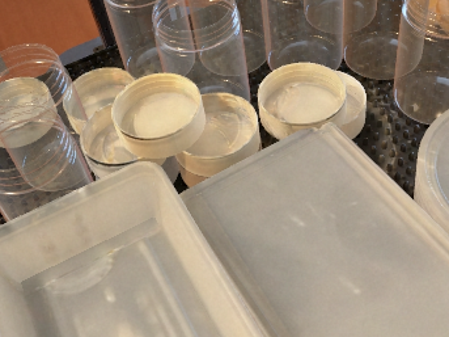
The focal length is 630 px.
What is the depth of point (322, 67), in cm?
45.4
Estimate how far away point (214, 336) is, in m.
0.354
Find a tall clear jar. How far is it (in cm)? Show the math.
Pixel: (308, 7)
Opposite edges: (261, 2), (344, 2)
Span in the image = 344 - 261 = 83 px
True span ≈ 6.0 cm
Distance = focal length · true span / span in the image = 630 · 6.0 / 83 = 45.5 cm
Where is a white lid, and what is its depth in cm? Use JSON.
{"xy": [159, 110], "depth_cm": 44.5}
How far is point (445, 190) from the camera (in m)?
0.372
